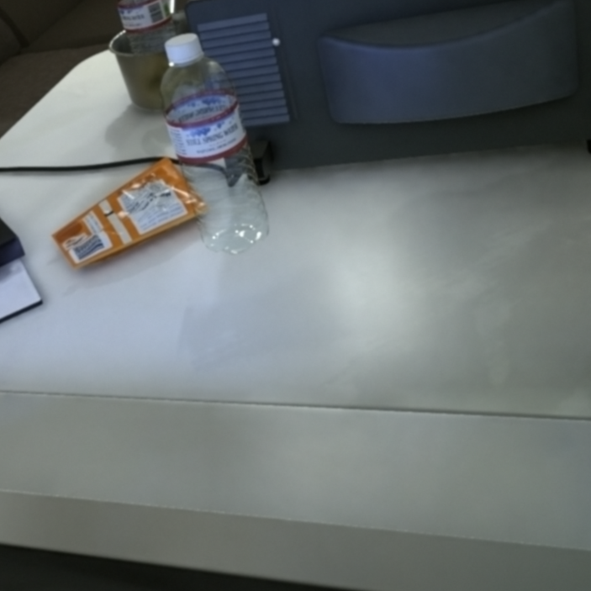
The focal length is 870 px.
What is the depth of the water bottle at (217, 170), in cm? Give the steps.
Actual size ≈ 17.6 cm
Opposite edges: (187, 61), (240, 252)
Size in the image = sqrt((240 - 187)^2 + (252 - 61)^2) = 198 px
Distance from the camera = focal length * actual size / size in the image = 870 * 17.6 / 198 = 77.3 cm
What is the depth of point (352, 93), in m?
0.765
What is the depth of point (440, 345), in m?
0.607
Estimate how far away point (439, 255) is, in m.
0.697
